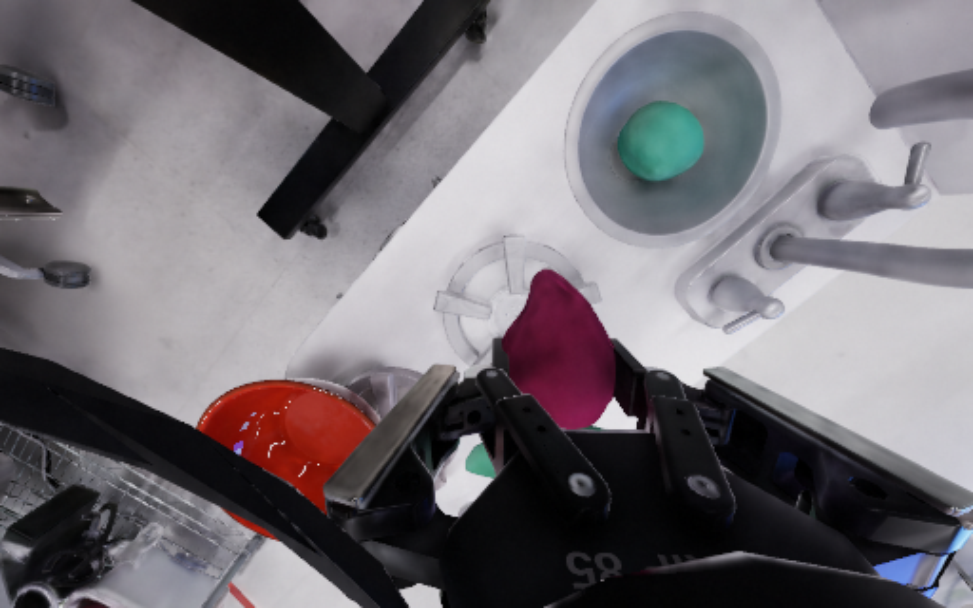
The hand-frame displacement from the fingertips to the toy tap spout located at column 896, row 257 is 19 cm to the right, 5 cm up and 2 cm forward.
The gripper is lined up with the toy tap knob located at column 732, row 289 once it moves 15 cm to the right and 1 cm up.
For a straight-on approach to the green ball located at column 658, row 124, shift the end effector 10 cm to the right and 14 cm up.
